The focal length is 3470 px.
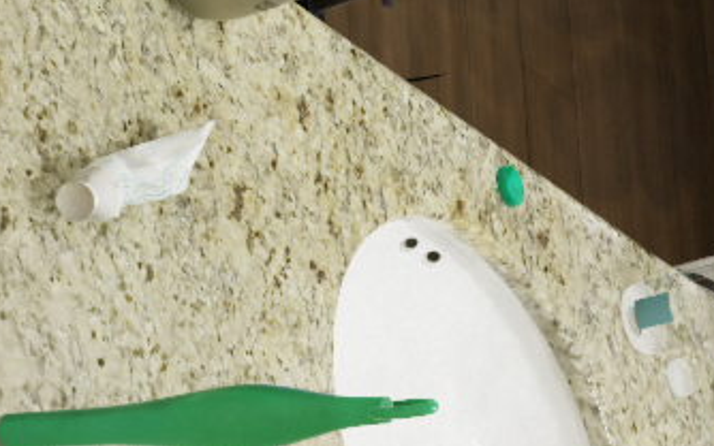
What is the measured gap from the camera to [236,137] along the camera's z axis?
2.323 metres

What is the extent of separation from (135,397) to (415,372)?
0.570 meters

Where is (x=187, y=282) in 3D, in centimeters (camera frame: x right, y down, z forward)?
(-10.8, 3.8, 222.3)

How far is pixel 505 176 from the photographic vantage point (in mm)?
2646

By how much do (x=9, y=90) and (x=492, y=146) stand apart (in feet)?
2.093

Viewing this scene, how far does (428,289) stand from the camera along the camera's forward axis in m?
2.659

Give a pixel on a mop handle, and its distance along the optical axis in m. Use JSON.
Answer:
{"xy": [187, 425], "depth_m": 1.705}

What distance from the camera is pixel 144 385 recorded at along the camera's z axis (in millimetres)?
2149

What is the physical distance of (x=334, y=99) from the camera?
8.059 feet

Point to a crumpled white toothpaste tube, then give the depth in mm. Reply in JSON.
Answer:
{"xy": [131, 171], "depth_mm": 2135}

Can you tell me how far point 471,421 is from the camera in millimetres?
2716

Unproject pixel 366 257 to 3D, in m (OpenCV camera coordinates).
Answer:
(0.007, 0.026, 2.591)

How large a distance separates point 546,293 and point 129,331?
59.7 cm

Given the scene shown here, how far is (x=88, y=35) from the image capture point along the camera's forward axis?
2.196 metres

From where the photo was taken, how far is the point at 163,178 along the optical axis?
216.3 cm
